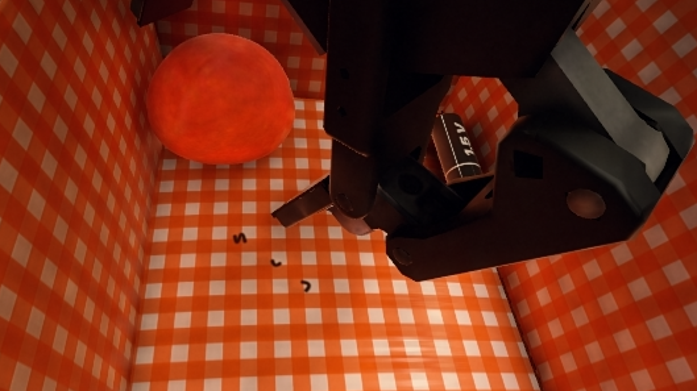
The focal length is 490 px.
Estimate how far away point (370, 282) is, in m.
0.169
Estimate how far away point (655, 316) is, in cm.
12.6
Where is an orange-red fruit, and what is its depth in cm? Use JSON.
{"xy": [203, 80], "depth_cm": 15.4}
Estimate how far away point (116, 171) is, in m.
0.143
